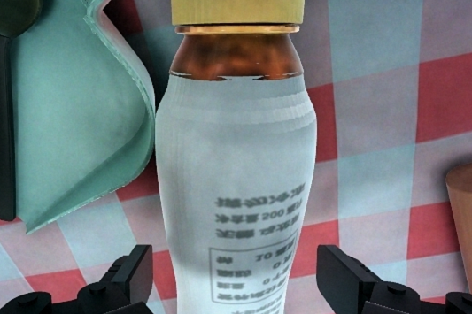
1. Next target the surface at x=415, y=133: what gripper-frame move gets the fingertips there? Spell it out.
Nine centimetres to the right, six centimetres up and one centimetre forward.
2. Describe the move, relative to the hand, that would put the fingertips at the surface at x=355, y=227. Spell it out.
Seven centimetres to the right, one centimetre up and three centimetres forward.
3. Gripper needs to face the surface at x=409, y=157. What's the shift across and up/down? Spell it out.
Nine centimetres to the right and five centimetres up.
